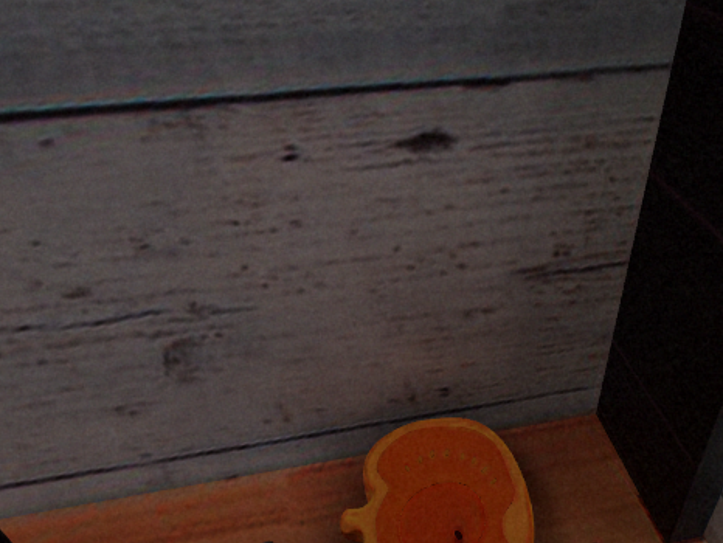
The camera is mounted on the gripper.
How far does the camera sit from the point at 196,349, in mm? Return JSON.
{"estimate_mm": 163}
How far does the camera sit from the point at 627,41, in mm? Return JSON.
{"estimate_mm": 123}
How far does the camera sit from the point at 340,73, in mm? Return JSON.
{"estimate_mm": 122}
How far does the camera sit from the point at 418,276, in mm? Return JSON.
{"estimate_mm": 157}
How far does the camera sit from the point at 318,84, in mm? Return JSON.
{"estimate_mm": 123}
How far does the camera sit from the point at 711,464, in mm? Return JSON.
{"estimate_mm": 146}
